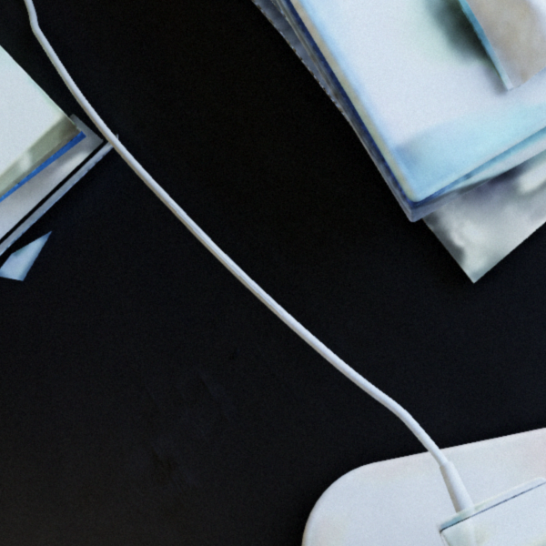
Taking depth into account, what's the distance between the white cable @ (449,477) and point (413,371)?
A straight line from the white cable @ (449,477) to point (413,371) would be 0.098 m long.
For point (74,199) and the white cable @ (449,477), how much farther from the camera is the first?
How much farther point (74,199) is than the white cable @ (449,477) from the camera: 0.137 m.
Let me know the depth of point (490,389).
Point (490,389) has a depth from the camera of 0.496 m.
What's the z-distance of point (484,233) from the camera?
The camera sees point (484,233) at a depth of 0.505 m.
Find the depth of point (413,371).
In this image, the depth of point (413,371) is roughly 0.503 m.
